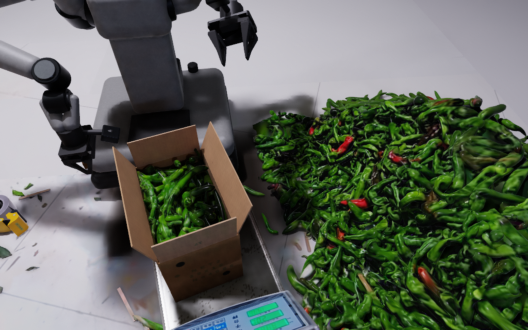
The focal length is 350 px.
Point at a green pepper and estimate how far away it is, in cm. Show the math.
Location: (298, 287)
Edge pixels: (287, 268), (305, 293)
Apparent span = √((305 - 287)² + (293 - 268)²) = 31 px
Real span ≈ 8.6 cm
Distance from the camera = focal length × real span / apparent span = 350 × 8.6 / 31 = 97.1 cm
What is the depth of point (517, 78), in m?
1.69
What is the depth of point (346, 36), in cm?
196.6
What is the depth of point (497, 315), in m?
0.79
